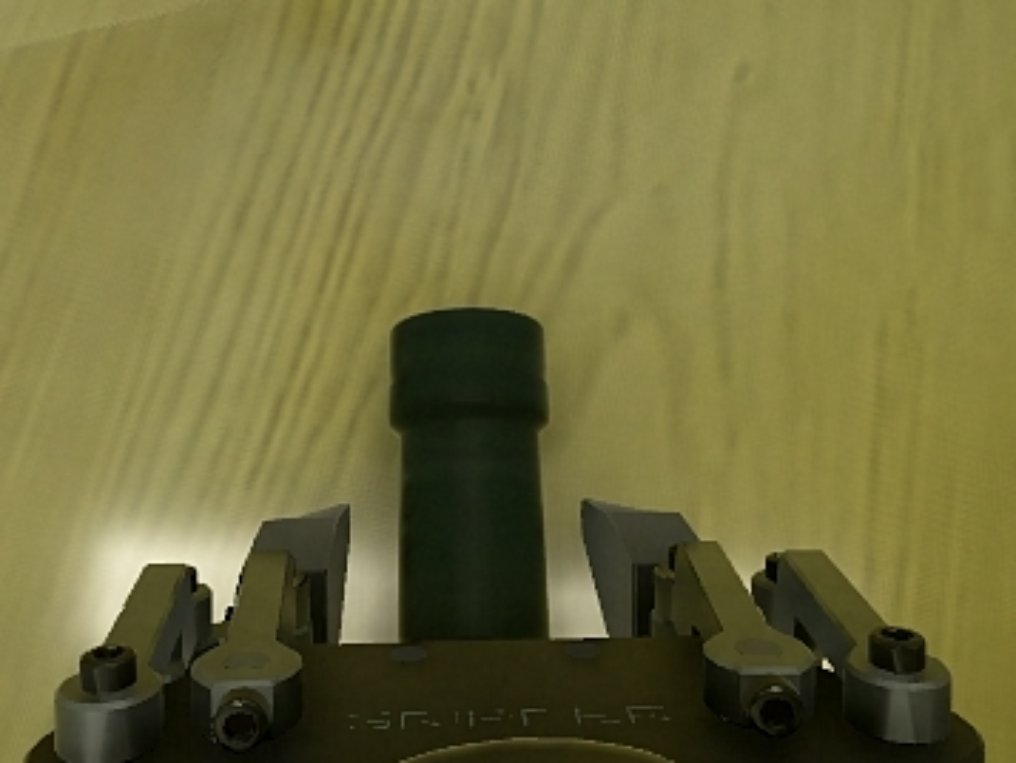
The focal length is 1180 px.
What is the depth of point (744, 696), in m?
0.115
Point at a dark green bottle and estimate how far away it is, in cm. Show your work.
Position in the image: (488, 539)
Opposite edges: (399, 475), (540, 475)
Size in pixels = 540 - 399 = 141 px
Physical size ~ 2.7 cm
Depth = focal length * physical size / size in pixels = 1180 * 2.7 / 141 = 22.6 cm
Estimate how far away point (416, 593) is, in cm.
21.5
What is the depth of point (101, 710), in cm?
10.9
